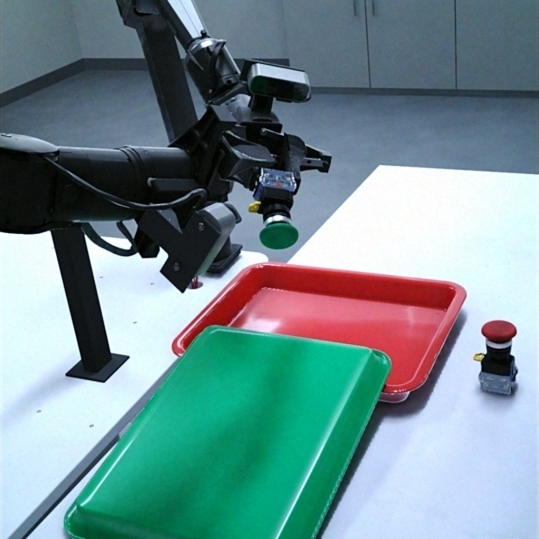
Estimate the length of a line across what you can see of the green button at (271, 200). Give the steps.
Physical size ≈ 8.0 cm
Edge pixels: (270, 169), (274, 249)
Apparent size = √((274 − 270)² + (249 − 169)²) = 80 px
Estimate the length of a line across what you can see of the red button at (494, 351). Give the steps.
Physical size ≈ 8.1 cm
Edge pixels: (494, 320), (496, 392)
Apparent size = √((496 − 494)² + (392 − 320)²) = 72 px
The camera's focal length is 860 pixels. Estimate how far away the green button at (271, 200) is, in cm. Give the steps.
Distance from the camera = focal length × physical size / apparent size = 860 × 8.0 / 80 = 86.0 cm
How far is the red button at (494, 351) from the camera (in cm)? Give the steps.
Distance from the camera = focal length × physical size / apparent size = 860 × 8.1 / 72 = 96.8 cm
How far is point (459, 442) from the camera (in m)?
0.882
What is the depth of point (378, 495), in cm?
82.6
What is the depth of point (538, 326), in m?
1.060
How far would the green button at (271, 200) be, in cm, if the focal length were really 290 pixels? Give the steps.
Distance from the camera = focal length × physical size / apparent size = 290 × 8.0 / 80 = 29.0 cm
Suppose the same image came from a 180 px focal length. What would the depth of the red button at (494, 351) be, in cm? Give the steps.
Distance from the camera = focal length × physical size / apparent size = 180 × 8.1 / 72 = 20.2 cm
